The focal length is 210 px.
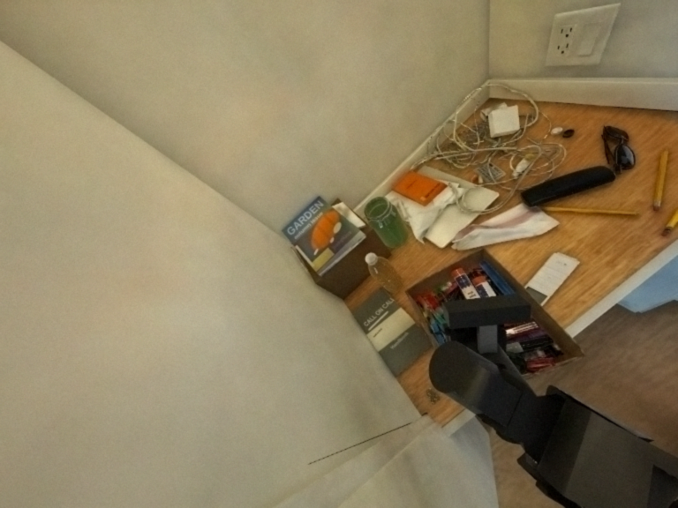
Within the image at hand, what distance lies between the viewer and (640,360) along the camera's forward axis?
30.61 inches

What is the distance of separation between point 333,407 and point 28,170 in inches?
14.97

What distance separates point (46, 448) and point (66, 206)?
19.4cm

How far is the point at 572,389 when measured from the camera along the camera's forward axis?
0.83m

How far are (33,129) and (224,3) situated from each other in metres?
0.37

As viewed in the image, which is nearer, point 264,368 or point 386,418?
point 264,368

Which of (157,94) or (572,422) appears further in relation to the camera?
(157,94)

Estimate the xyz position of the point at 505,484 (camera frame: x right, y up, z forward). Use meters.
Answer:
(0.651, -0.903, 0.812)

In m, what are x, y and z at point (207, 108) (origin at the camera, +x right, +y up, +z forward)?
(-0.278, 0.310, 0.440)

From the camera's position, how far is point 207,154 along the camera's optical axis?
485 mm

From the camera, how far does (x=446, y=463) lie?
33.1cm

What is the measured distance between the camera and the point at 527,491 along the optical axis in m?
0.78

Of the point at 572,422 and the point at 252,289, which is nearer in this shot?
the point at 572,422

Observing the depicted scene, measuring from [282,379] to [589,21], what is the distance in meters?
0.95

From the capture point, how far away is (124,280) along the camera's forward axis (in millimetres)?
174

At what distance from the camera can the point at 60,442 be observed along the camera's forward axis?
0.10 metres

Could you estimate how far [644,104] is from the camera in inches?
19.47
